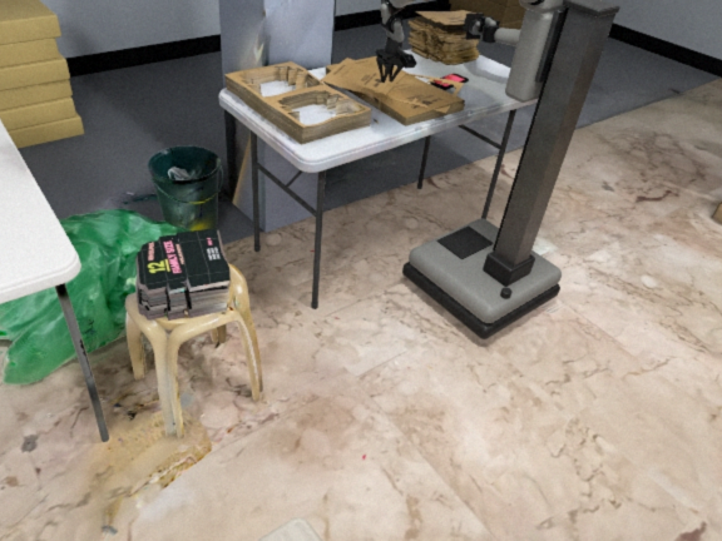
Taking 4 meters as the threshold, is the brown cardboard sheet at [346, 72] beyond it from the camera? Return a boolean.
False
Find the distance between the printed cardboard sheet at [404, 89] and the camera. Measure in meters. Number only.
2.21
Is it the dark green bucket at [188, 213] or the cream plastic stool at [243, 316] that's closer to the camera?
cream plastic stool
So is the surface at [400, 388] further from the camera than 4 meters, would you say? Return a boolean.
False
